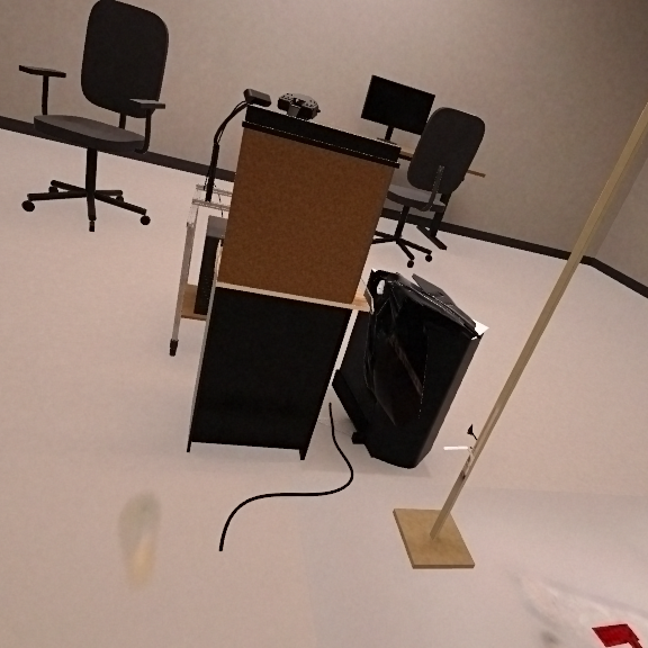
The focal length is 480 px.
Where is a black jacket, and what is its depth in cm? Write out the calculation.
Pixel: (393, 316)
Edge pixels: (366, 384), (440, 288)
Size in pixels = √((440 − 366)² + (384 − 288)²) = 121 px
Physical size ≈ 39.6 cm
Depth = focal length × physical size ÷ size in pixels = 480 × 39.6 ÷ 121 = 157.1 cm
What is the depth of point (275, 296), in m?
1.193
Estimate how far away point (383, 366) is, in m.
1.494
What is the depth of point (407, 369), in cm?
136.3
